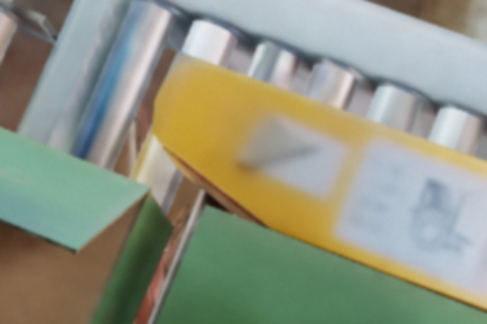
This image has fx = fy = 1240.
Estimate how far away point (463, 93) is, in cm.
71.4
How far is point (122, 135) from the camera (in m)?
0.728
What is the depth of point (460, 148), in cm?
70.7
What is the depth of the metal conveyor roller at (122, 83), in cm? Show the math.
Physical size ≈ 2.8 cm
Endpoints: (100, 74), (144, 93)
Apparent size = √((144 - 100)² + (93 - 74)²) = 48 px
Depth = focal length · physical size / apparent size = 1240 · 2.8 / 48 = 72.3 cm
